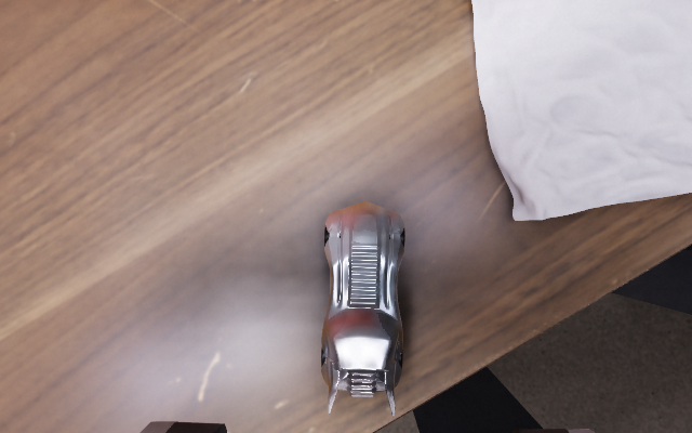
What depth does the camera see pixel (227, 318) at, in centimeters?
16.2
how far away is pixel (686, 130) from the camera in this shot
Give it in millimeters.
154
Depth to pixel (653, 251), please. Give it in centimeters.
15.8
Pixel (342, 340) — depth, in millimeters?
141
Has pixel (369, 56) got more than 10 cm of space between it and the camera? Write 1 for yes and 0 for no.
1
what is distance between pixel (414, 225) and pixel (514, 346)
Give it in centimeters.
6.2
